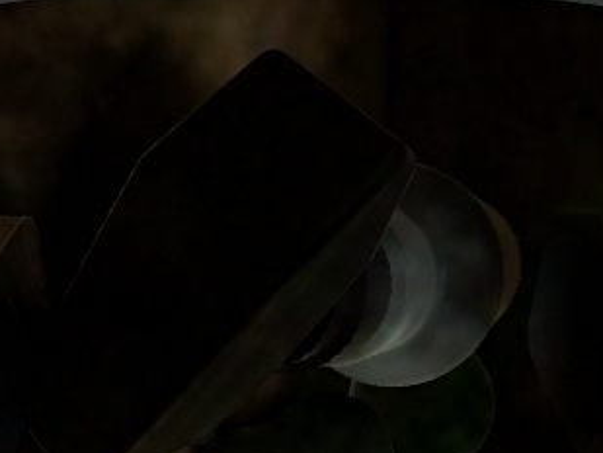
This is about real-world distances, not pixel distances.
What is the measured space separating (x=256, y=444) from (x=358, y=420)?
0.184 ft

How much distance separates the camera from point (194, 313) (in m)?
0.07

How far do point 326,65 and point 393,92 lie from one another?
0.08 meters

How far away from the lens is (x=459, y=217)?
162 millimetres

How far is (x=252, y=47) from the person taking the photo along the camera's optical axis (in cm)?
15.8

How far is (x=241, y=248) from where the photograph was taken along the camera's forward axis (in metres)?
0.07

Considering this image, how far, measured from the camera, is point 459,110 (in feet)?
0.90

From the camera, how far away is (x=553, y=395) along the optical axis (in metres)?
0.07

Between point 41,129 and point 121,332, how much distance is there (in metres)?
0.04

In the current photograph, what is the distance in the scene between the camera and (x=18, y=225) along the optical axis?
67mm

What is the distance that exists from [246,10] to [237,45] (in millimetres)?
11

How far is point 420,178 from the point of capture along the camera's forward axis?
169 mm

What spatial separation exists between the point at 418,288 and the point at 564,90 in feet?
0.54

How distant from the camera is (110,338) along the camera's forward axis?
7.5 centimetres

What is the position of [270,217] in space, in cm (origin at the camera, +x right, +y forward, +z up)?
(-0.3, 6.9, 0.1)

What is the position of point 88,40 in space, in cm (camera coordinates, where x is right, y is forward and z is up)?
(-3.7, 10.2, 3.2)

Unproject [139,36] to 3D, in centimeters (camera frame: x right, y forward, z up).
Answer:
(-3.1, 11.5, 3.7)
